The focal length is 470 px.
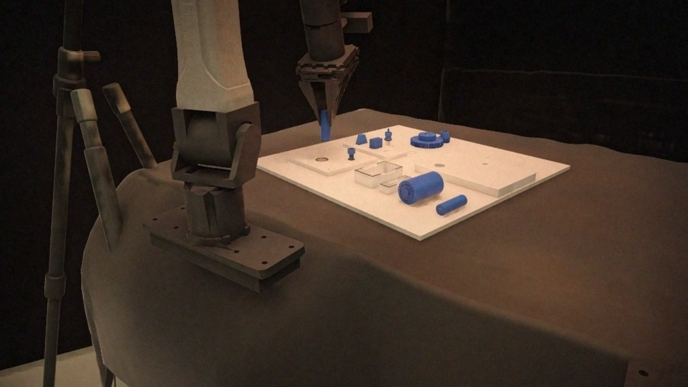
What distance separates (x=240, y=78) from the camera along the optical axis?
47.9 centimetres

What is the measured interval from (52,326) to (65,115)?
15.98 inches

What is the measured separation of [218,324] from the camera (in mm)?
545

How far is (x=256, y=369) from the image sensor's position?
1.695 ft

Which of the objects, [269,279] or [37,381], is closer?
[269,279]

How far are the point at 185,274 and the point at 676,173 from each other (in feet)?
2.533

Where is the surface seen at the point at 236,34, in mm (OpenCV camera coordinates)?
(-108, -159, 469)

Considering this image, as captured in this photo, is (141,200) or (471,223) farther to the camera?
(141,200)

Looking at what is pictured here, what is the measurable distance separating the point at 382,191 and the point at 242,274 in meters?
0.260

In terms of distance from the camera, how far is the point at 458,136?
973mm

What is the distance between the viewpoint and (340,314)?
524 millimetres

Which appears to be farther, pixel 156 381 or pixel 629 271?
pixel 156 381

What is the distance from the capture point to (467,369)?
0.460 m

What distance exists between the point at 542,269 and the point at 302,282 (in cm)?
25.8

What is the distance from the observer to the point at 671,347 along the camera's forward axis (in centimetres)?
37.4

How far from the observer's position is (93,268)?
0.711 m

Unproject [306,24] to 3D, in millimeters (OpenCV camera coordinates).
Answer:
(-56, -251, 697)
